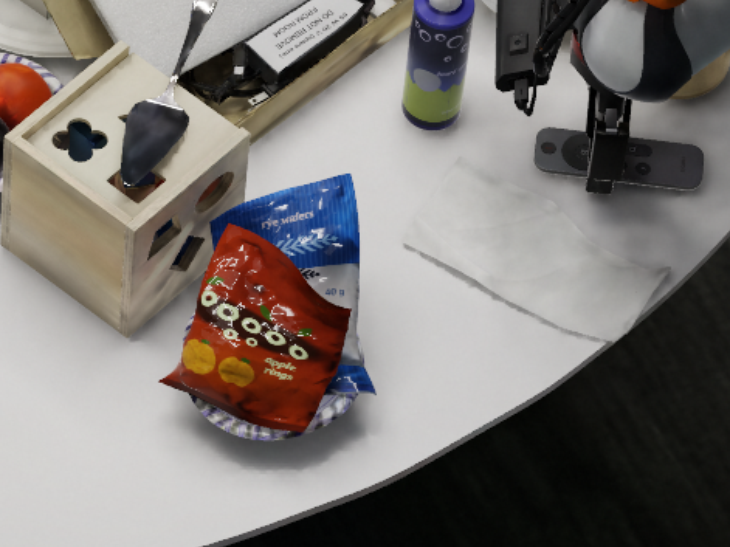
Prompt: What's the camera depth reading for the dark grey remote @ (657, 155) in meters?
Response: 4.50

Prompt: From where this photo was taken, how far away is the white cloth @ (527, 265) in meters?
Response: 4.43

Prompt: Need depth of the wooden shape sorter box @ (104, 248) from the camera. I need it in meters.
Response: 4.29

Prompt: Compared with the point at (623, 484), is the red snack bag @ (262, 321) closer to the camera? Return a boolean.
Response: True

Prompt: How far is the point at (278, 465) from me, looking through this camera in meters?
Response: 4.29

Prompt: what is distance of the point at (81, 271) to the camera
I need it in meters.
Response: 4.34

